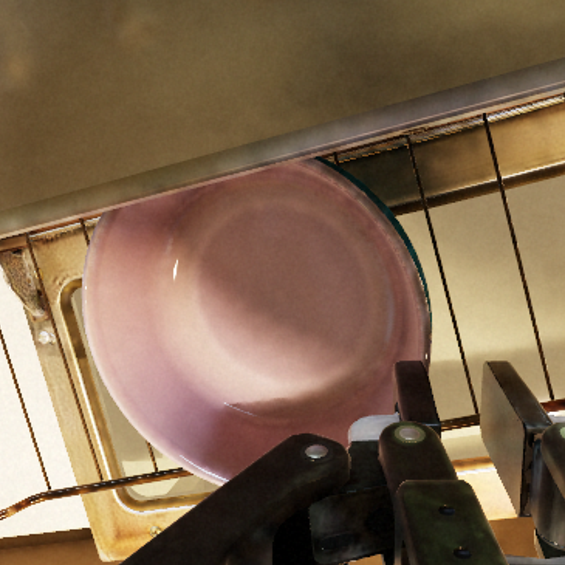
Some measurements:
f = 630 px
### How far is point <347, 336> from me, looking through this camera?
222 millimetres

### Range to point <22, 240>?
349 millimetres

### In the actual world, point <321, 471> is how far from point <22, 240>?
286 millimetres

